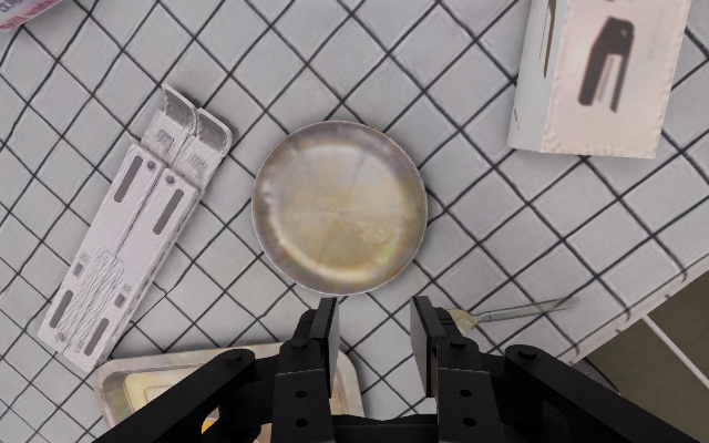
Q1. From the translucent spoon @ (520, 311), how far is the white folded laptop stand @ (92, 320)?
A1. 37.1 cm.

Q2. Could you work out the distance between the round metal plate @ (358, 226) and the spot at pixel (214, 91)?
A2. 15.6 cm.

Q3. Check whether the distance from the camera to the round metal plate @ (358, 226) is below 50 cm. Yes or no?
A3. Yes.

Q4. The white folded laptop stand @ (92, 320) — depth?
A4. 33.9 cm.

